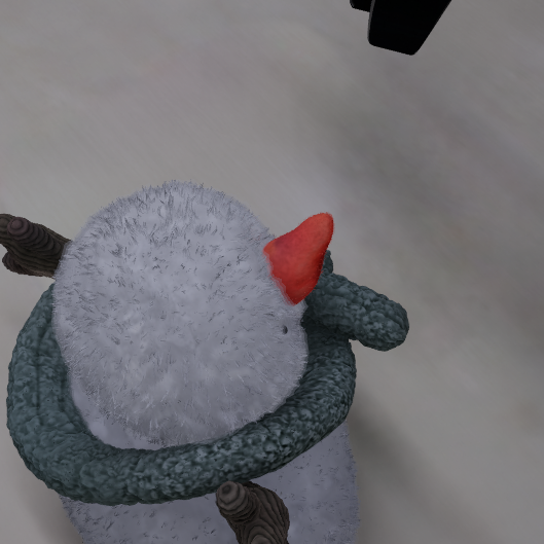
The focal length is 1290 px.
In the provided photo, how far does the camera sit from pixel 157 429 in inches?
19.16

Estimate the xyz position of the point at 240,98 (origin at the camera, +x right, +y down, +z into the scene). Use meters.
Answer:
(-0.020, -0.107, 0.787)

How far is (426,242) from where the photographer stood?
0.711 m

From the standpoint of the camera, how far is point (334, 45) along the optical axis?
808mm

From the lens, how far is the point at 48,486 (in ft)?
1.666

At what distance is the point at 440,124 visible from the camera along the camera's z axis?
2.499ft

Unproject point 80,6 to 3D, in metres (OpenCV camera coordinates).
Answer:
(-0.128, -0.178, 0.850)

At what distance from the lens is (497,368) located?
2.167ft

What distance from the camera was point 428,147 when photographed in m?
0.752

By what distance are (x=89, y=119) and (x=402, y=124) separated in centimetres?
19.0

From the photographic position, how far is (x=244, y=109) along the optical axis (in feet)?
2.564

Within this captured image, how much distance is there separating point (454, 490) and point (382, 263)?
13.7 cm

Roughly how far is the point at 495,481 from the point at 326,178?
0.681 feet
